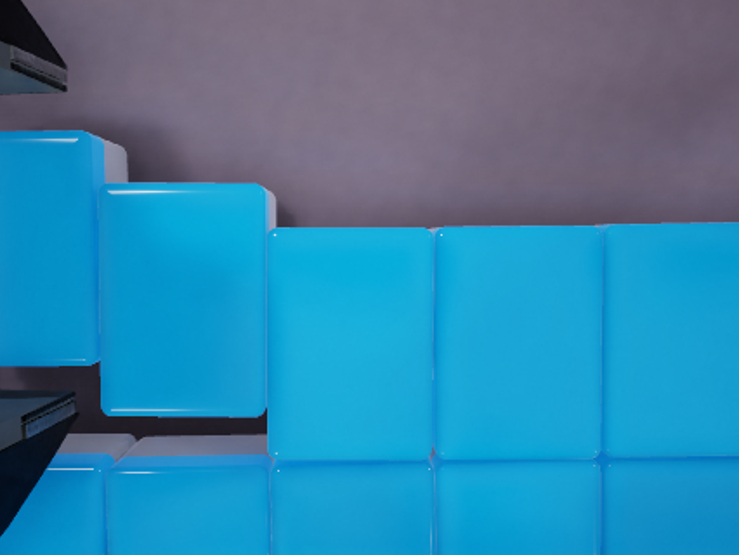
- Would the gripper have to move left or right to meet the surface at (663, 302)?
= right
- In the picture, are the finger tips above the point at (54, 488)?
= yes
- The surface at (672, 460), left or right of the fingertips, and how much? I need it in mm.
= 146 right
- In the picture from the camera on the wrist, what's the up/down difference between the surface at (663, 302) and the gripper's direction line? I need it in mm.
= 13 down
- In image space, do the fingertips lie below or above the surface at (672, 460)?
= above
